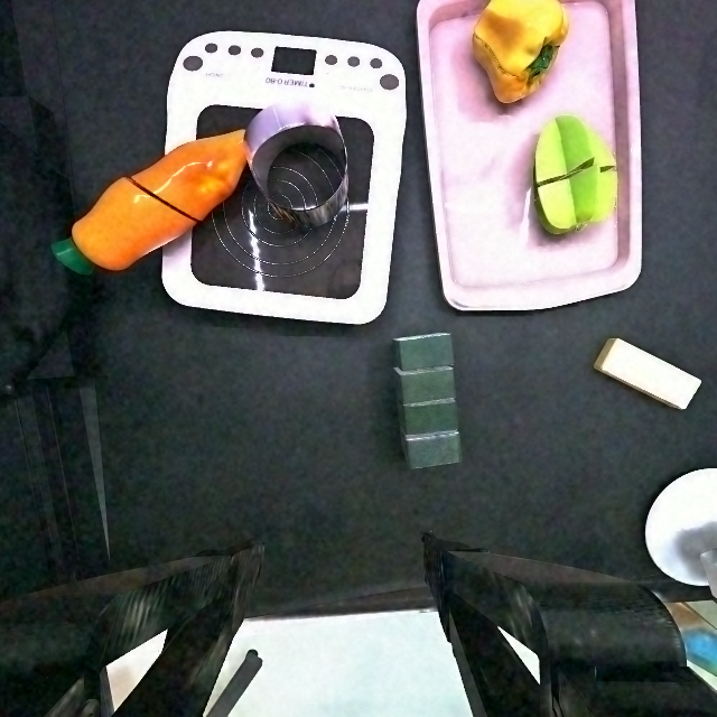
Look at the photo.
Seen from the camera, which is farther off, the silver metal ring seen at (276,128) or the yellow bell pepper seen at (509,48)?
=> I'd go with the yellow bell pepper.
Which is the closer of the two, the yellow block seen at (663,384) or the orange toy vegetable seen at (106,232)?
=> The orange toy vegetable is nearer the lens.
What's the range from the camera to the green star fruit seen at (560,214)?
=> Around 22 cm.
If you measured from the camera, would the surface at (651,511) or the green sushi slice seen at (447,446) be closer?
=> It's the green sushi slice seen at (447,446).
